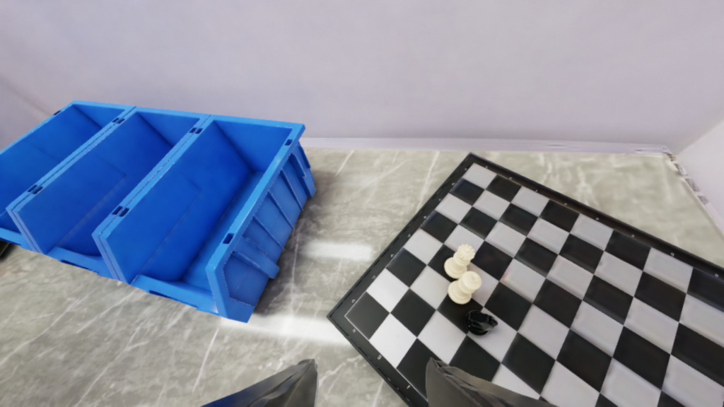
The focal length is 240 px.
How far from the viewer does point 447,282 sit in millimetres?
274

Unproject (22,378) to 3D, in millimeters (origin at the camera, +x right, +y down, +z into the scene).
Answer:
(-410, 212, 288)

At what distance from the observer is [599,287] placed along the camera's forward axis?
0.255 meters

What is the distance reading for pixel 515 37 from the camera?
29.1 cm

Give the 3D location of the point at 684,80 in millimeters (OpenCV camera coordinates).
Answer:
(413, -157, 305)

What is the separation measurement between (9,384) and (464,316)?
54.3 cm

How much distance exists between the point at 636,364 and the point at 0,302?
2.589 ft

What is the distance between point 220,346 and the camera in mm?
284

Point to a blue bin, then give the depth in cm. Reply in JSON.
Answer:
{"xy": [60, 146], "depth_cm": 41.0}

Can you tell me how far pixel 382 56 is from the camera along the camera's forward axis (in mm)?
328

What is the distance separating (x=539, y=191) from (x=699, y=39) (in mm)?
224

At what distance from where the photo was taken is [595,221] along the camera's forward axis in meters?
0.294

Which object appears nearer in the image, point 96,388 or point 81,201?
point 96,388

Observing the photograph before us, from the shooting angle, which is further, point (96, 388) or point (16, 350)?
point (16, 350)

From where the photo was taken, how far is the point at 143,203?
0.276 m

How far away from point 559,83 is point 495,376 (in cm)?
37.7

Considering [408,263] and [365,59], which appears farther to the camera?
[365,59]

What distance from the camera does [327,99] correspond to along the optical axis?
402 mm
